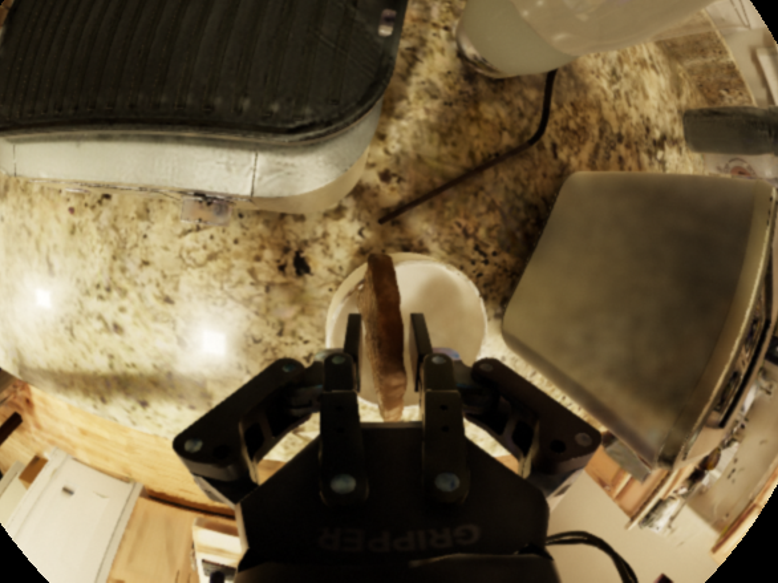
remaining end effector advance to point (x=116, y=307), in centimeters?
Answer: approximately 3.6 centimeters
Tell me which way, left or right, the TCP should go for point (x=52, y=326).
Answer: left
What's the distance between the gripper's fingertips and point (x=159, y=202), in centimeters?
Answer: approximately 18.9 centimeters
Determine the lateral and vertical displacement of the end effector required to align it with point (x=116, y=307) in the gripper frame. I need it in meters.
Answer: 0.227 meters left, 0.015 meters down
